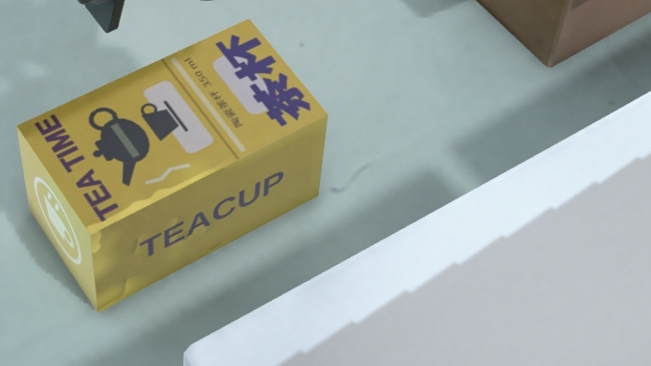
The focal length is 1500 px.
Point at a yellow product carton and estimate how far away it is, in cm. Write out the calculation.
Position in the image: (253, 130)
Edge pixels: (42, 227), (305, 87)
Size in the image = √((305 - 42)² + (227 - 87)²) = 298 px
True size ≈ 18.0 cm
Depth = focal length · true size / size in the image = 1500 · 18.0 / 298 = 90.6 cm
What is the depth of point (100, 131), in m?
0.872
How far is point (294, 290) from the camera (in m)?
0.441
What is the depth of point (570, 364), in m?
0.435
